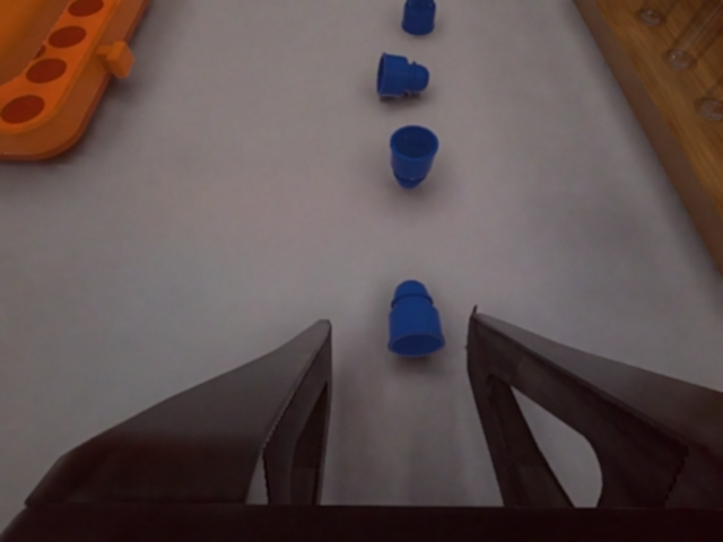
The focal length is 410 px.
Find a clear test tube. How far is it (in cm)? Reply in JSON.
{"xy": [686, 43], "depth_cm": 15.9}
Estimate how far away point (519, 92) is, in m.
0.18
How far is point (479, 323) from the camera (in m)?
0.10
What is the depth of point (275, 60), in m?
0.19
